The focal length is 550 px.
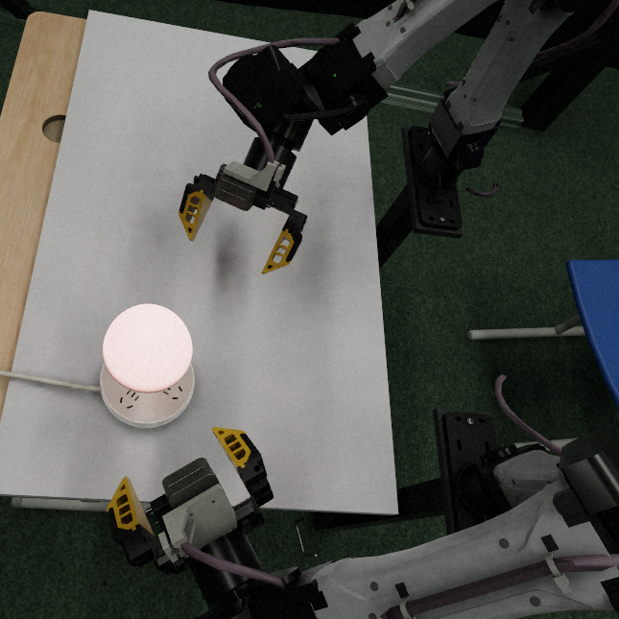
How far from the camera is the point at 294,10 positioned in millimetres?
1996

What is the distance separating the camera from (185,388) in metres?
0.66

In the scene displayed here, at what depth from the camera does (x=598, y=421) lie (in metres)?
1.62

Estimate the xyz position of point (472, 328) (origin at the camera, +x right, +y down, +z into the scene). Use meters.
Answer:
(0.459, 0.056, 1.635)

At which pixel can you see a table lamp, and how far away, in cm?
(161,389), 53.5 cm

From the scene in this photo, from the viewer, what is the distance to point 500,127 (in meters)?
2.04

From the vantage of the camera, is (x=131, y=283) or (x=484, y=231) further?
(x=484, y=231)

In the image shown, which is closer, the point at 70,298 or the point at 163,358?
the point at 163,358

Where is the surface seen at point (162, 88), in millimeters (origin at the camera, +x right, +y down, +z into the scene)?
(-244, -364, 883)

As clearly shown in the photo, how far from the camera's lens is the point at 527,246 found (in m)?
1.83

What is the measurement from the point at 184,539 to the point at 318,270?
0.49 meters

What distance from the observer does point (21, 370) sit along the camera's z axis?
2.086 ft

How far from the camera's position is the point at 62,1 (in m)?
1.72

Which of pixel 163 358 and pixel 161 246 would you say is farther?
pixel 161 246

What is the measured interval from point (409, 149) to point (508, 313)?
35.00 inches

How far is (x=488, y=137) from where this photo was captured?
0.82 metres

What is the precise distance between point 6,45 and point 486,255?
1.61 metres

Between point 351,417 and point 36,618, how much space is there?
2.691 ft
